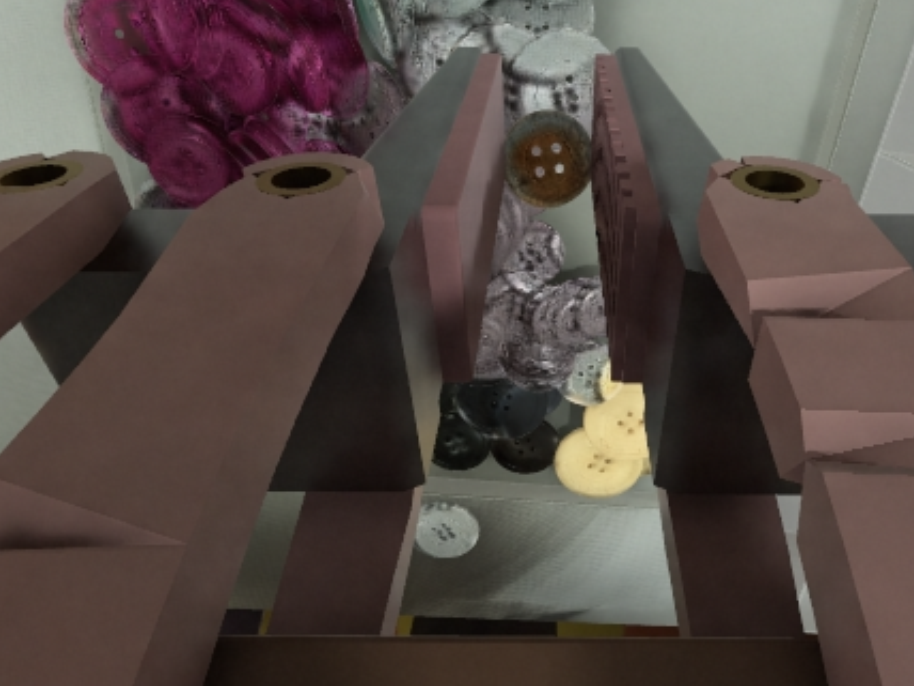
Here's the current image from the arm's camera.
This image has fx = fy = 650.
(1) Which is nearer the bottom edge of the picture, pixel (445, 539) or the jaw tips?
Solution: Pixel (445, 539) is nearer the bottom of the picture than the jaw tips.
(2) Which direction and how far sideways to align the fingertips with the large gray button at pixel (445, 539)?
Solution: About 4.0 centimetres to the left.
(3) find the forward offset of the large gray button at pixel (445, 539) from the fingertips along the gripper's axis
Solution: Estimated 4.5 centimetres.
